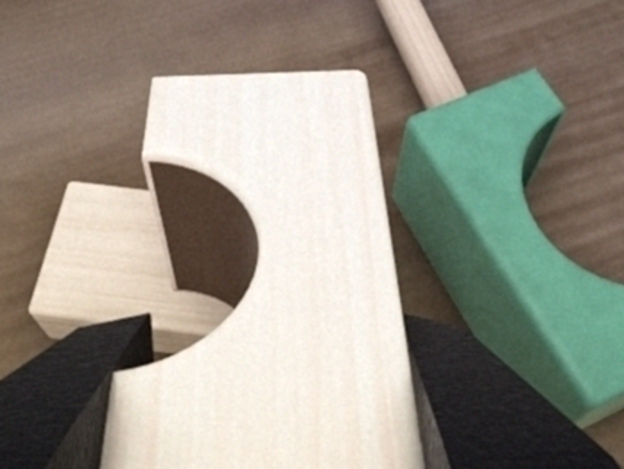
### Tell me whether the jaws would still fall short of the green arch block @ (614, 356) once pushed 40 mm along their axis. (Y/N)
N

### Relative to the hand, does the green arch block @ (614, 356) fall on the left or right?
Looks like right.

